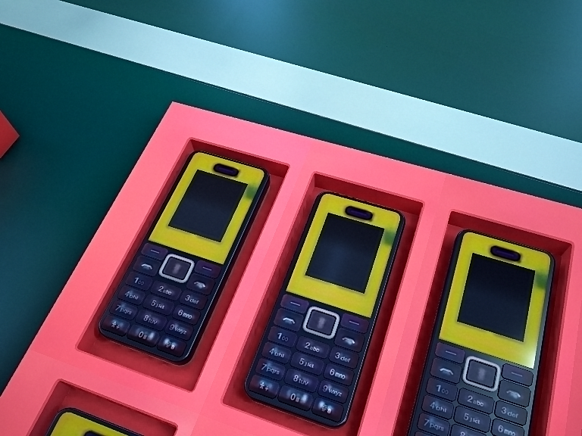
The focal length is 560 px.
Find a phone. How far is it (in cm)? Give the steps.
Pixel: (499, 321)
Opposite edges: (431, 331), (541, 358)
Span in pixels = √((541 - 431)² + (358 - 331)²) = 113 px
Actual span ≈ 4.9 cm
Depth = focal length × actual span / span in pixels = 560 × 4.9 / 113 = 24.3 cm
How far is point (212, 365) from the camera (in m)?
0.26
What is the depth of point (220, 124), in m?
0.33
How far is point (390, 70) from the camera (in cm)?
38.1
